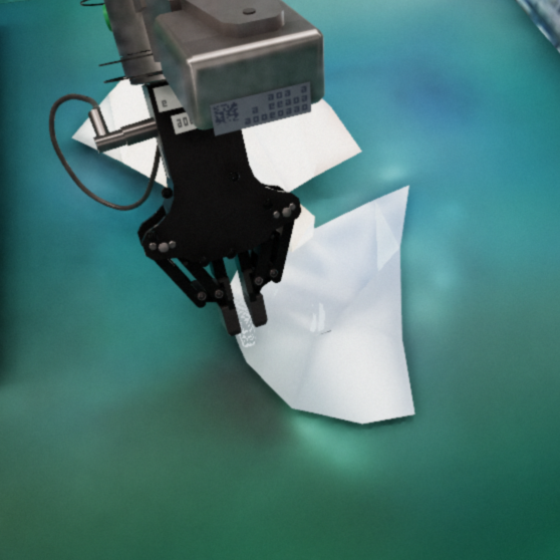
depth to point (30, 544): 325 mm
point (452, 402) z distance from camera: 377 mm
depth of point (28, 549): 324 mm
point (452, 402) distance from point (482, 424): 21 mm
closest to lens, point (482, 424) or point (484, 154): Point (482, 424)
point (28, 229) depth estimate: 417 mm
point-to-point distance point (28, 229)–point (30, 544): 200 mm
